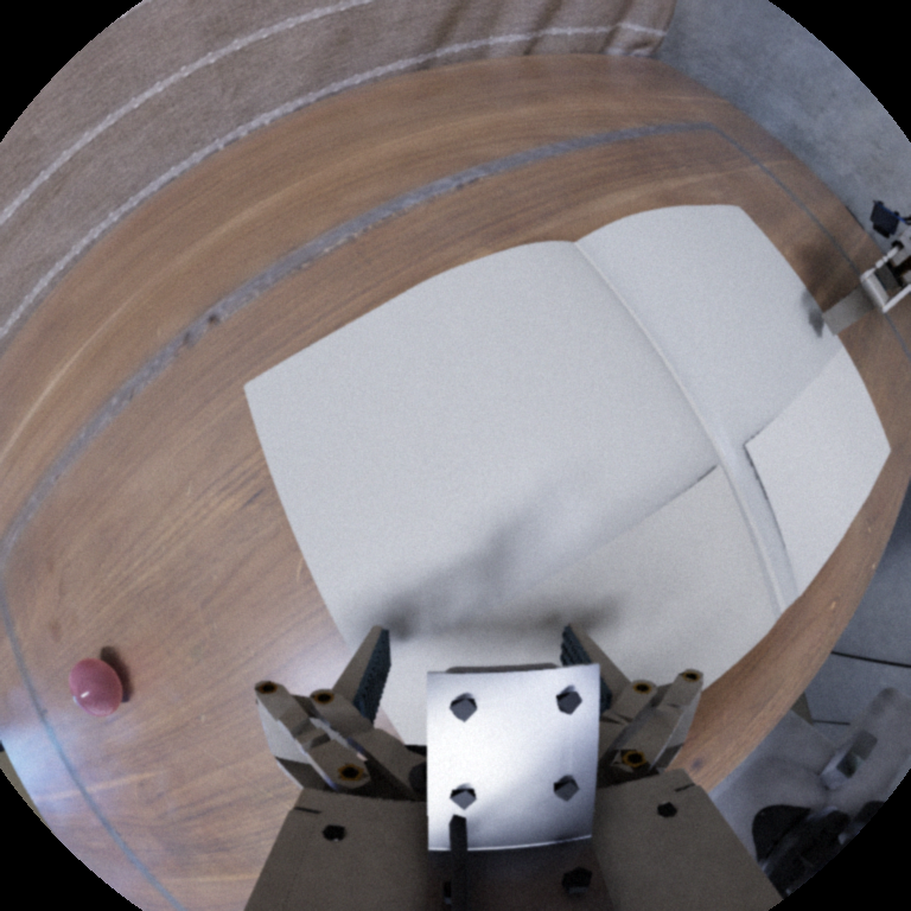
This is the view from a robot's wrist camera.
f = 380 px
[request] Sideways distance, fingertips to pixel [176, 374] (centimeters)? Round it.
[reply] 20cm left or so.
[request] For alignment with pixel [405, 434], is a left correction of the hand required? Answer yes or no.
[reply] yes
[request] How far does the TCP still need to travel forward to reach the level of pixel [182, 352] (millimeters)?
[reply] Looks like 50mm.
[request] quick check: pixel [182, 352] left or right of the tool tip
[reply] The answer is left.
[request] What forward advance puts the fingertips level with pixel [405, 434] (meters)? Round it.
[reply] It's 0.03m.
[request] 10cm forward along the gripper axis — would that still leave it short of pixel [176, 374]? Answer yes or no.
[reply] no
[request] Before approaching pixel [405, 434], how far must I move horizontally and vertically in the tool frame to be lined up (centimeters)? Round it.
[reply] Move the gripper 3cm left and 9cm up.
